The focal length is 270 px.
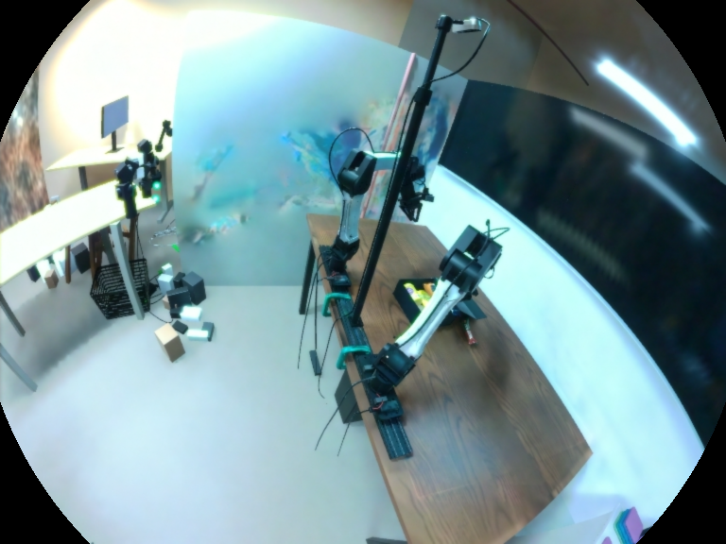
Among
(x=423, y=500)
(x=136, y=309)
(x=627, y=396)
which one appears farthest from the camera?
(x=136, y=309)

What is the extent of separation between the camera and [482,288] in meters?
1.365

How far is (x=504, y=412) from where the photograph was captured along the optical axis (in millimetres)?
717

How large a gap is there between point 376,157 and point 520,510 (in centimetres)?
114.1

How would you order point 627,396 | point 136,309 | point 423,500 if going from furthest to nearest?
point 136,309 → point 627,396 → point 423,500

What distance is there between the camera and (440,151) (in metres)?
1.660

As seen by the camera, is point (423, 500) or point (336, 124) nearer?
point (423, 500)

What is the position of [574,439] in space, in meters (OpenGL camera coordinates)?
(0.807, -0.641, -0.639)

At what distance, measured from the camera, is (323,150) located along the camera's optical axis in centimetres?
143.4

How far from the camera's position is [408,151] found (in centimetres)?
52.5

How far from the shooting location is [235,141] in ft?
4.008

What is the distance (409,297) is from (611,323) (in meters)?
0.829

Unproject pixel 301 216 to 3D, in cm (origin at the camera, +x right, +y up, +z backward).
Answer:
(-40.3, 36.0, -167.1)

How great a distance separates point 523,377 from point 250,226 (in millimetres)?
1694

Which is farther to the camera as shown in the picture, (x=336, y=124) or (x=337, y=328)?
(x=336, y=124)

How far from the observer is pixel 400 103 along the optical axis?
4.477ft

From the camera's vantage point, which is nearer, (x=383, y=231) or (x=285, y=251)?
(x=383, y=231)

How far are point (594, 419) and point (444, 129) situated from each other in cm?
184.0

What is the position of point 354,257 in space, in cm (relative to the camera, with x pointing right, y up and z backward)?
(-3.7, 6.7, -120.7)

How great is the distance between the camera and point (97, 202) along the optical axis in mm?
986

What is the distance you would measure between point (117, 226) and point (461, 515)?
5.944ft

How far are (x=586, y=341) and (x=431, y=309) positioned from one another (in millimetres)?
812

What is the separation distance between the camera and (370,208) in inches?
70.80
